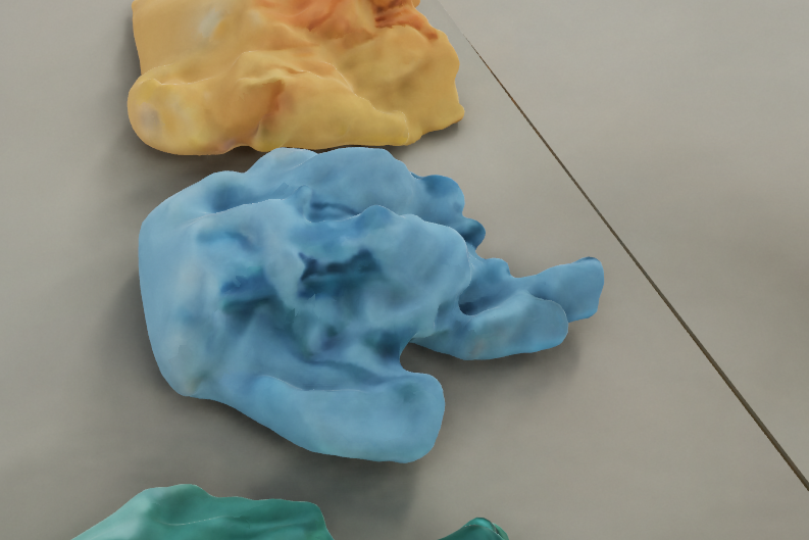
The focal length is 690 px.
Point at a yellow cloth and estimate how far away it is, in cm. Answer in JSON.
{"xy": [274, 44], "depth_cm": 47.8}
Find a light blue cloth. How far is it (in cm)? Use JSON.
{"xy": [255, 332], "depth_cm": 35.6}
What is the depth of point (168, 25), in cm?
53.1
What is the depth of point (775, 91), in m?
0.55
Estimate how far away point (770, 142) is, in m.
0.51
